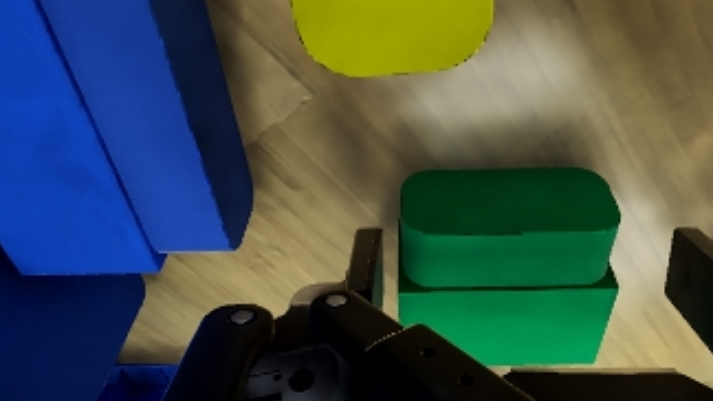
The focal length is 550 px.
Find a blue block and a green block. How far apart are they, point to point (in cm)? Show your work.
Blue block: at (23, 362), depth ~ 14.5 cm
Green block: at (546, 234), depth ~ 14.3 cm
Difference in the image plane ~ 14.2 cm
Depth difference = 14.5 - 14.3 = 0.2 cm
Total distance = sqrt(difference in the image plane**2 + depth difference**2) = sqrt(14.2**2 + 0.2**2) = 14.2 cm
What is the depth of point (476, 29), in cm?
7.8
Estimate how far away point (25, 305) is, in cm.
15.1
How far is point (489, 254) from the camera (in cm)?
14.8
